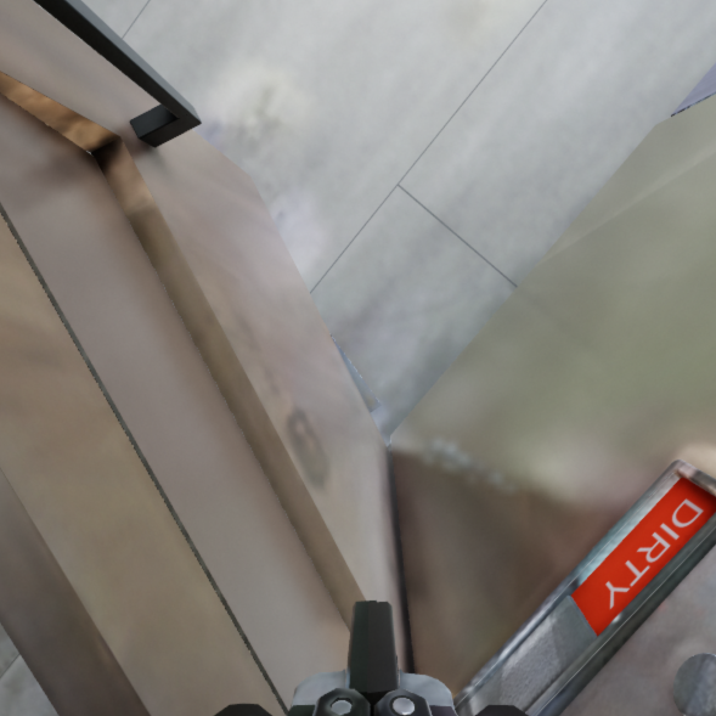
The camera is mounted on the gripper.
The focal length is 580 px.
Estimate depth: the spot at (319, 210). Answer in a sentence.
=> The spot at (319, 210) is at a depth of 91.8 cm.
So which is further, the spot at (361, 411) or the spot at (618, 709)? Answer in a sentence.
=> In terms of distance to the camera, between the spot at (361, 411) and the spot at (618, 709) the larger belongs to the spot at (361, 411).
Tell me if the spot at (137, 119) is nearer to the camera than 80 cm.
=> yep
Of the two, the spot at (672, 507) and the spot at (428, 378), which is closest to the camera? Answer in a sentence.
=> Looking at the spot at (672, 507) and the spot at (428, 378), what sits nearer the lens is the spot at (672, 507).
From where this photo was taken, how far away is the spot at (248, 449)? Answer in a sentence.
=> The spot at (248, 449) sits 33.1 cm from the camera.
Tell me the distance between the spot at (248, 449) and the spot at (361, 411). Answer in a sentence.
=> Between the spot at (248, 449) and the spot at (361, 411), the distance is 44.5 cm.
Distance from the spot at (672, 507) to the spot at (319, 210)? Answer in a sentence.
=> A straight line from the spot at (319, 210) to the spot at (672, 507) would be 75.4 cm long.
